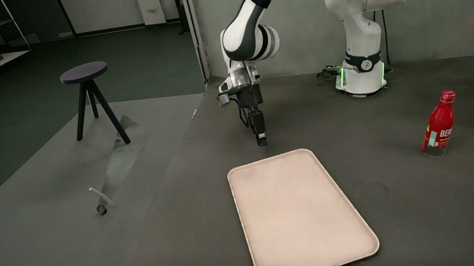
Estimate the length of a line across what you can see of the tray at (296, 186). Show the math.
True size ≈ 26.7 cm
Edges: (243, 230), (347, 198)
Apparent size = √((347 − 243)² + (230 − 198)²) = 109 px
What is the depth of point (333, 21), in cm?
120.5
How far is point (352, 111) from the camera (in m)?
1.038
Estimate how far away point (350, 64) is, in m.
1.062
